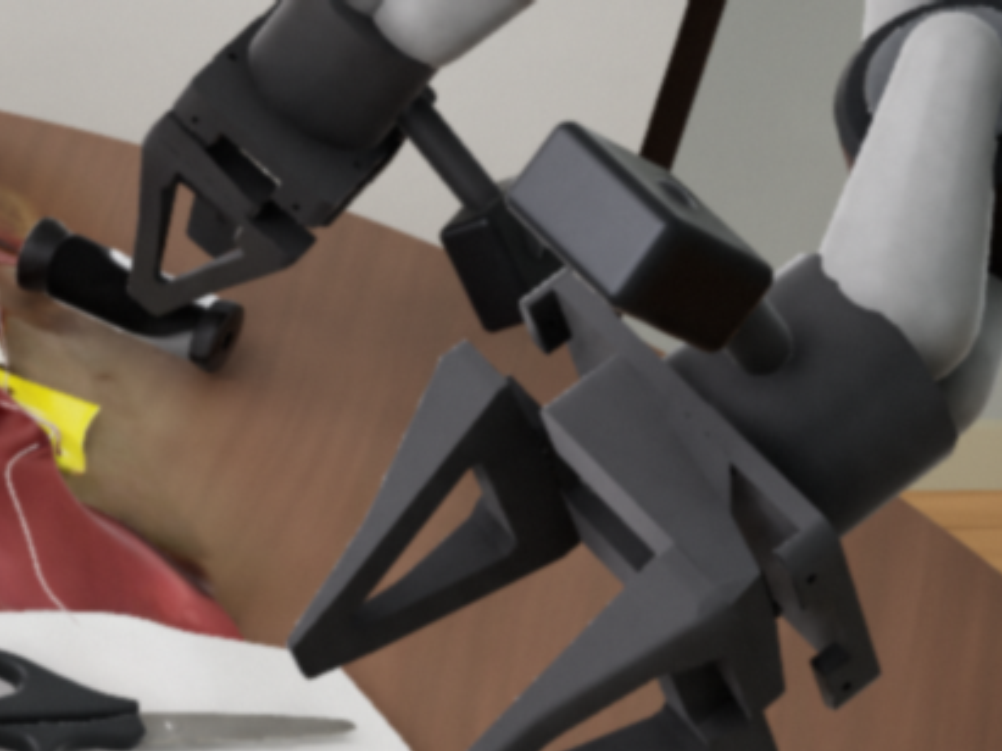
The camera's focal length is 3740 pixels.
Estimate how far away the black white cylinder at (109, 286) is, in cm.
136.3
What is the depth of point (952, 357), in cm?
83.0
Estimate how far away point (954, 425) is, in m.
0.83
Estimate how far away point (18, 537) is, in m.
1.23
